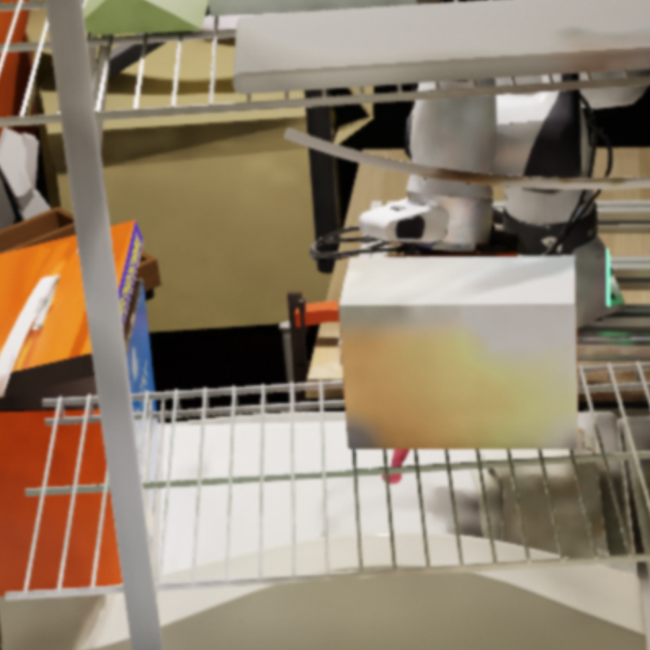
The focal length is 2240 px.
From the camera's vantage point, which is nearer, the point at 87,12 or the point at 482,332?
the point at 87,12

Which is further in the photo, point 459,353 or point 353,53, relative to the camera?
point 459,353

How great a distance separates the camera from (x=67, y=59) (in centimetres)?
148.0

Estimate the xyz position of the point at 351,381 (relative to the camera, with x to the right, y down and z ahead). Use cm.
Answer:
(2.2, 4.5, 180.5)

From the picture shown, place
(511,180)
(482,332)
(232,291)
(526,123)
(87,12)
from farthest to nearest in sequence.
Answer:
1. (232,291)
2. (526,123)
3. (482,332)
4. (87,12)
5. (511,180)

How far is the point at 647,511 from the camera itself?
231.2 centimetres

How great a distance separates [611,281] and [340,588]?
101.6cm

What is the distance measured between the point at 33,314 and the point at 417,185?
40.4cm

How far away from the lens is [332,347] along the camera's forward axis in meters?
2.877

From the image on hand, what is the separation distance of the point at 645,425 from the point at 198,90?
1451mm

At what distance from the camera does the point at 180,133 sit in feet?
12.073

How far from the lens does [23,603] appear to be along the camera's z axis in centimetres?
210.4

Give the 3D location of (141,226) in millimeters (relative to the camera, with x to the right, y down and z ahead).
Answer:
(-311, -167, 3792)

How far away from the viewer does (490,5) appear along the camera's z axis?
62.86 inches

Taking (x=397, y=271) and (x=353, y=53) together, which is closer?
(x=353, y=53)

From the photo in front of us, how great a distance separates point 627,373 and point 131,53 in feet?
2.374

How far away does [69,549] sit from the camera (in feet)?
7.057

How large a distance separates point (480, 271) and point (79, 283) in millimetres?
528

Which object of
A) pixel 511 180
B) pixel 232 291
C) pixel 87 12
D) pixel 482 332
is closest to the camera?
pixel 511 180

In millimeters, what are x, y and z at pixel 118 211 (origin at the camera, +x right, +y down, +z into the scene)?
(-348, -191, 3780)

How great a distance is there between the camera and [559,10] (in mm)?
1580

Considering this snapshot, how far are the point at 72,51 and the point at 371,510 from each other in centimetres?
96.9

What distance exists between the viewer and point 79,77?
4.874ft
